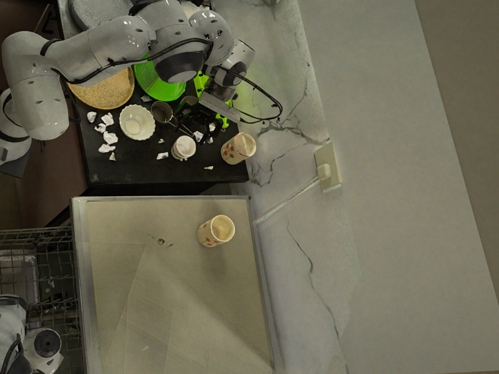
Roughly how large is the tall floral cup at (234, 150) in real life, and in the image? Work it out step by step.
True size ≈ 12.0 cm
Endpoints: (223, 158), (253, 139)
Size in the image = √((253 − 223)² + (158 − 139)²) = 36 px
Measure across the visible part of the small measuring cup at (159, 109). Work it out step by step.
True size ≈ 7.6 cm
Endpoints: (155, 101), (166, 123)
Size in the image = √((166 − 155)² + (123 − 101)²) = 25 px
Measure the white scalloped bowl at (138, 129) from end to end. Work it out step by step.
True size ≈ 11.6 cm
Endpoints: (135, 104), (139, 140)
Size in the image = √((139 − 135)² + (140 − 104)²) = 36 px
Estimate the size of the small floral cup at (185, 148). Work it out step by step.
True size ≈ 7.1 cm
Endpoints: (185, 135), (185, 157)
Size in the image = 157 − 135 = 22 px
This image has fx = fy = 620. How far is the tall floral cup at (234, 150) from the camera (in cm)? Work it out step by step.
Depth = focal length × true size / size in the image = 620 × 12.0 / 36 = 206.7 cm
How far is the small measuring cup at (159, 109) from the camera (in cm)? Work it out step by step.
Depth = focal length × true size / size in the image = 620 × 7.6 / 25 = 188.5 cm
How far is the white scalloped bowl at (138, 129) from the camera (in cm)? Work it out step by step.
Depth = focal length × true size / size in the image = 620 × 11.6 / 36 = 199.8 cm
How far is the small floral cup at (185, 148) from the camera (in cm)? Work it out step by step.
Depth = focal length × true size / size in the image = 620 × 7.1 / 22 = 200.1 cm
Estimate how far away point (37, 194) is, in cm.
228.0
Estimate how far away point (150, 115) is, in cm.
191.2
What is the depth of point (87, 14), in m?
1.94
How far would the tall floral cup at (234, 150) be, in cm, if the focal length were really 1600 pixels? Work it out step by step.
Depth = focal length × true size / size in the image = 1600 × 12.0 / 36 = 533.3 cm
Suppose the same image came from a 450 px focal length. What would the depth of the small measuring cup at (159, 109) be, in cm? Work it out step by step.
Depth = focal length × true size / size in the image = 450 × 7.6 / 25 = 136.8 cm
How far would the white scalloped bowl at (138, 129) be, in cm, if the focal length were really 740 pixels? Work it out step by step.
Depth = focal length × true size / size in the image = 740 × 11.6 / 36 = 238.4 cm
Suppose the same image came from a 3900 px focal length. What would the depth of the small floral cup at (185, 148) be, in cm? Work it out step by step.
Depth = focal length × true size / size in the image = 3900 × 7.1 / 22 = 1258.6 cm
